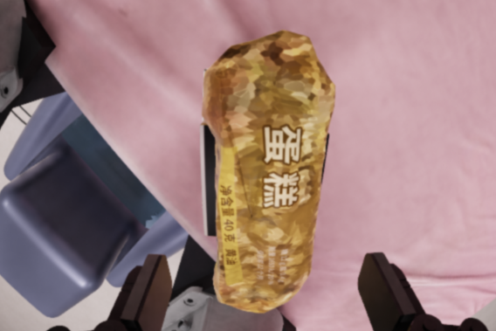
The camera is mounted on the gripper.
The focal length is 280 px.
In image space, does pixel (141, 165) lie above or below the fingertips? Pixel (141, 165) appears above the fingertips in the image.
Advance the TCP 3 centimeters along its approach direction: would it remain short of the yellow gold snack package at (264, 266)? Yes.
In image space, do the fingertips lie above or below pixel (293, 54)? In the image, the fingertips are below pixel (293, 54).
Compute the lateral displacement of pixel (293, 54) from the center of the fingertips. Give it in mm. Probably 14 millimeters right.
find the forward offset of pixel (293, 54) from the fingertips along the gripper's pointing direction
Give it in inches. Roughly 2.0 inches ahead of the tips.
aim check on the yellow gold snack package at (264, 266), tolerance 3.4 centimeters No.
